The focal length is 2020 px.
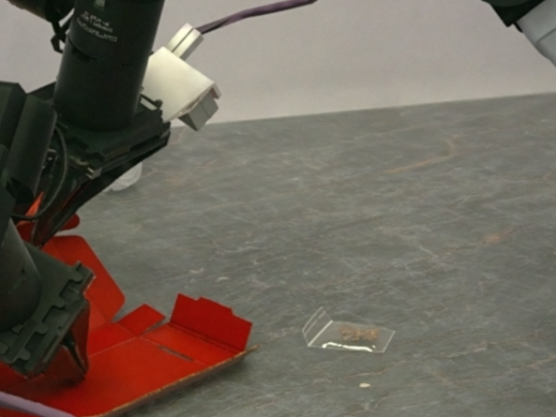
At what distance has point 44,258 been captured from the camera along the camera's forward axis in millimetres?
1269

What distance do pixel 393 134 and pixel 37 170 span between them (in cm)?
67.8

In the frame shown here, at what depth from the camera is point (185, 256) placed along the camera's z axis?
1.547m

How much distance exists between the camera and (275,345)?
139.9 centimetres

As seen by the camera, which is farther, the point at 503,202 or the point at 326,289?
the point at 503,202

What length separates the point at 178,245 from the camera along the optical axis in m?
1.568

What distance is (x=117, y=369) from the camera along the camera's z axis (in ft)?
4.438

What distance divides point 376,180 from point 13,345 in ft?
1.768

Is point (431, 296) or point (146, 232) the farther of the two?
point (146, 232)

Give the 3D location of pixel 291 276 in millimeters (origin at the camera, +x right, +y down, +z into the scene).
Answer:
(10, 51, 1513)

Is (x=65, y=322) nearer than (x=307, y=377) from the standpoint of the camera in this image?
Yes

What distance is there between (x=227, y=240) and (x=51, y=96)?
255mm

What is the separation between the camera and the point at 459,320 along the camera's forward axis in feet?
4.737

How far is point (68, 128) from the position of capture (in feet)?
4.432

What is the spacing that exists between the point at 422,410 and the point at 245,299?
0.693 feet

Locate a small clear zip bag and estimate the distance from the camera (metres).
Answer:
[377, 337], 1.398 metres

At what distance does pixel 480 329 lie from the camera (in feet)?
4.695

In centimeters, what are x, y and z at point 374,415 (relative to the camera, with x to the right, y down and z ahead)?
(6.2, 13.3, 130.2)
